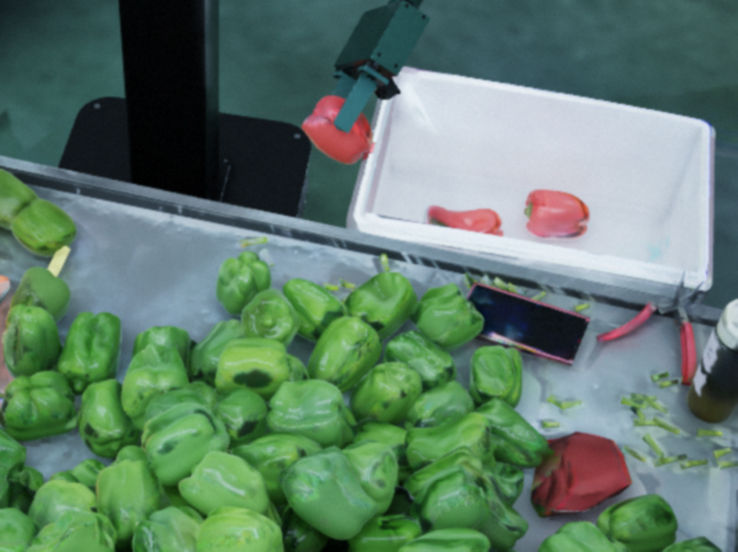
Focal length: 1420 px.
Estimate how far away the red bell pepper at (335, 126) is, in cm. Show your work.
Physical size ~ 8.9 cm
Edges: (314, 110), (367, 152)
Size in pixels = sqrt((367 - 314)**2 + (152 - 110)**2) = 68 px
Depth = focal length * physical size / size in pixels = 1420 * 8.9 / 68 = 185.9 cm
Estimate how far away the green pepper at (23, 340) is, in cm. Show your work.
Physical size ~ 7.1 cm
Edges: (3, 344), (57, 334)
Size in pixels = sqrt((57 - 3)**2 + (344 - 334)**2) = 55 px
Depth = focal length * physical size / size in pixels = 1420 * 7.1 / 55 = 183.3 cm
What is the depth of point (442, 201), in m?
2.41
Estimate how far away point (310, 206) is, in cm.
317.2
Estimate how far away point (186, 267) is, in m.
2.04
